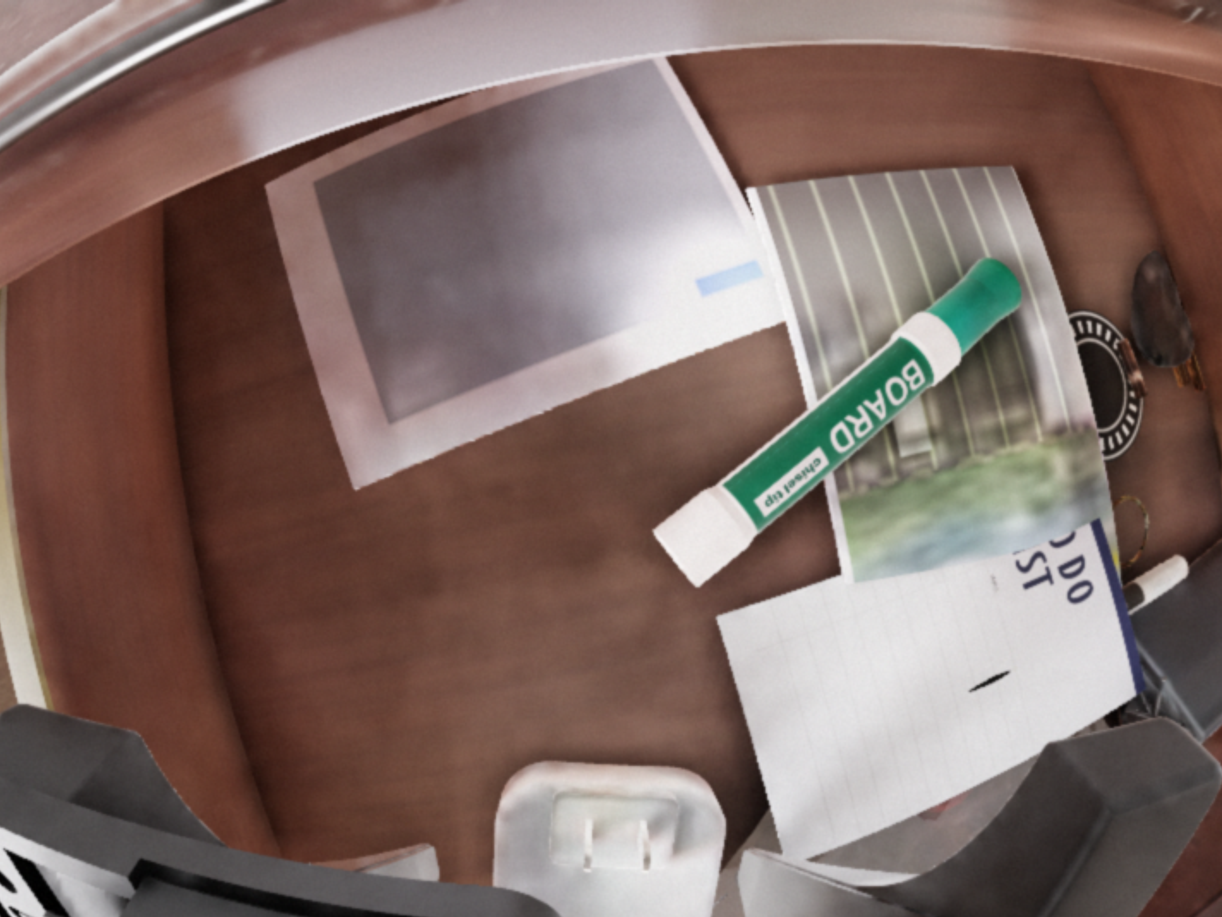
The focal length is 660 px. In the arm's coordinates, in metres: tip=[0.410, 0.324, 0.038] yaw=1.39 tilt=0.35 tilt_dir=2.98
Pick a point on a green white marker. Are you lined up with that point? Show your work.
Green white marker: at (919, 366)
Spot straight below the gripper: (589, 859)
Error right in the picture ≈ 0.081 m
Error up in the picture ≈ 0.123 m
Picture right, in the arm's axes = (cos(yaw), sin(yaw)) = (cos(1.39), sin(1.39)) = (0.180, 0.984)
Picture up, in the arm's axes = (-sin(yaw), cos(yaw)) = (-0.984, 0.180)
Move = error right · picture right + error up · picture up = 0.081 · (0.180, 0.984) + 0.123 · (-0.984, 0.180) = (-0.106, 0.102) m
Target = tip + move = (0.410, 0.324) + (-0.106, 0.102) = (0.304, 0.426) m
Length of the move = √((-0.106)² + 0.102²) = 0.147 m
Lined up (within 0.02 m)? 0.147 ≥ 0.02, so no
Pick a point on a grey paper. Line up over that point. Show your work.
Grey paper: at (641, 234)
Spot straight below the gripper: (589, 859)
Error right in the picture ≈ 0.011 m
Error up in the picture ≈ 0.161 m
Picture right, in the arm's axes = (cos(yaw), sin(yaw)) = (cos(1.39), sin(1.39)) = (0.180, 0.984)
Picture up, in the arm's axes = (-sin(yaw), cos(yaw)) = (-0.984, 0.180)
Move = error right · picture right + error up · picture up = 0.011 · (0.180, 0.984) + 0.161 · (-0.984, 0.180) = (-0.156, 0.040) m
Target = tip + move = (0.410, 0.324) + (-0.156, 0.040) = (0.254, 0.364) m
Length of the move = √((-0.156)² + 0.040²) = 0.161 m
Lined up already (within 0.02 m)? 0.161 ≥ 0.02, so no
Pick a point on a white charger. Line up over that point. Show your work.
White charger: at (598, 819)
Spot straight below the gripper: (589, 859)
Error right in the picture ≈ 0.002 m
Error up in the picture ≈ 0.012 m
Picture right, in the arm's axes = (cos(yaw), sin(yaw)) = (cos(1.39), sin(1.39)) = (0.180, 0.984)
Picture up, in the arm's axes = (-sin(yaw), cos(yaw)) = (-0.984, 0.180)
Move = error right · picture right + error up · picture up = 0.002 · (0.180, 0.984) + 0.012 · (-0.984, 0.180) = (-0.011, 0.004) m
Target = tip + move = (0.410, 0.324) + (-0.011, 0.004) = (0.399, 0.328) m
Length of the move = √((-0.011)² + 0.004²) = 0.012 m
Lined up already (within 0.02 m)? 0.012 < 0.02, so yes
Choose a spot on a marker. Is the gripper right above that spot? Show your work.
Marker: at (1176, 565)
Spot straight below the gripper: (589, 859)
Error right in the picture ≈ 0.196 m
Error up in the picture ≈ 0.068 m
Picture right, in the arm's axes = (cos(yaw), sin(yaw)) = (cos(1.39), sin(1.39)) = (0.180, 0.984)
Picture up, in the arm's axes = (-sin(yaw), cos(yaw)) = (-0.984, 0.180)
Move = error right · picture right + error up · picture up = 0.196 · (0.180, 0.984) + 0.068 · (-0.984, 0.180) = (-0.032, 0.205) m
Target = tip + move = (0.410, 0.324) + (-0.032, 0.205) = (0.378, 0.529) m
Length of the move = √((-0.032)² + 0.205²) = 0.207 m
Lined up (within 0.02 m)? 0.207 ≥ 0.02, so no
